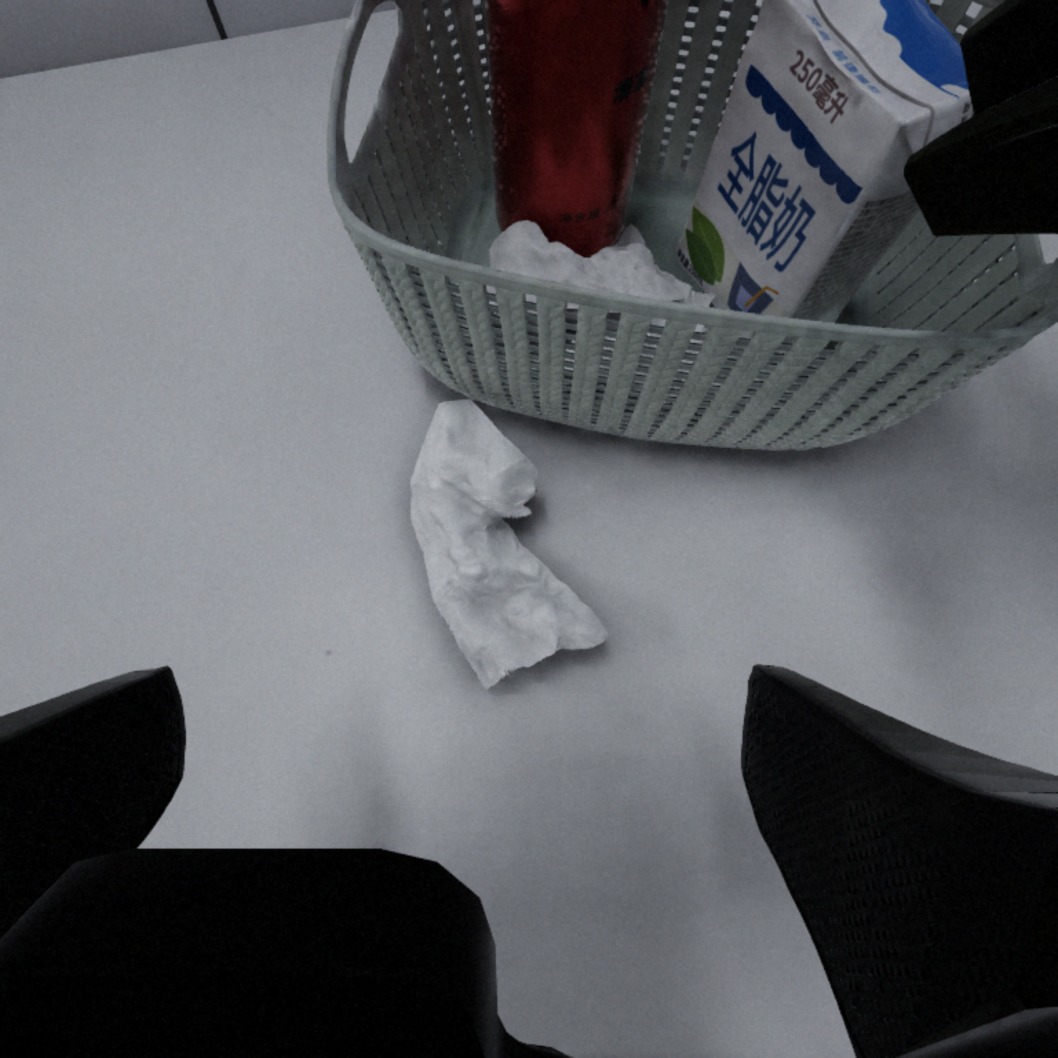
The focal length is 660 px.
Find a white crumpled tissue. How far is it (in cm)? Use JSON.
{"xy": [467, 579], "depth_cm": 22.5}
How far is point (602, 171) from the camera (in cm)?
23.5
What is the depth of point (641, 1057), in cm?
19.2
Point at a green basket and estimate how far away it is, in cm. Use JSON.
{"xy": [887, 374], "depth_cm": 18.5}
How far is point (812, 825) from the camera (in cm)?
9.3
